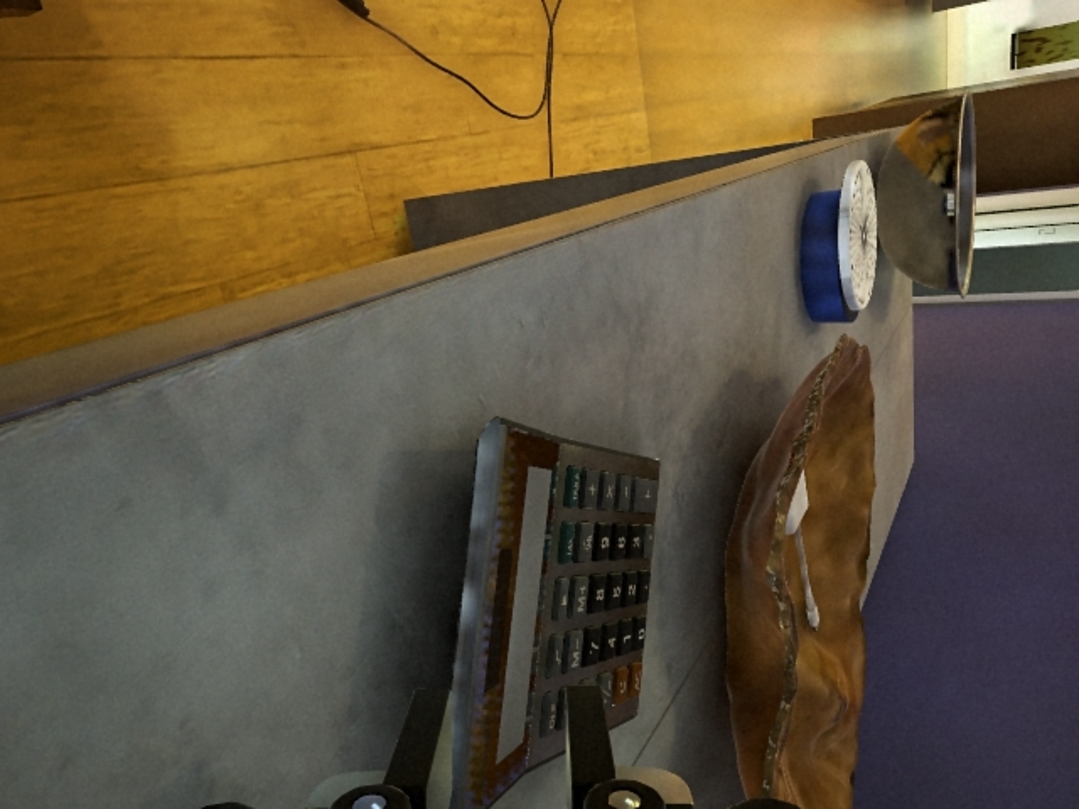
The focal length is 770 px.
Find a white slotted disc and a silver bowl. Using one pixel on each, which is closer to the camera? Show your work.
White slotted disc: at (862, 255), depth ≈ 54.2 cm
Silver bowl: at (917, 245), depth ≈ 71.8 cm
Comparison: 54.2 < 71.8
Closer: white slotted disc
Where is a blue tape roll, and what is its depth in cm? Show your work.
Pixel: (815, 225)
Edge pixels: (814, 192), (834, 323)
Size in pixels = √((834 - 814)² + (323 - 192)²) = 133 px
Real size ≈ 9.3 cm
Distance from the camera = focal length · real size / size in pixels = 770 · 9.3 / 133 = 53.8 cm
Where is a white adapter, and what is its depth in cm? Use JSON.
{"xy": [794, 521], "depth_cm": 45.3}
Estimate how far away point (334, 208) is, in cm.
117.6
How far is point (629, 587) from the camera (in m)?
0.287
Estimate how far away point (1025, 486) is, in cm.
95.7
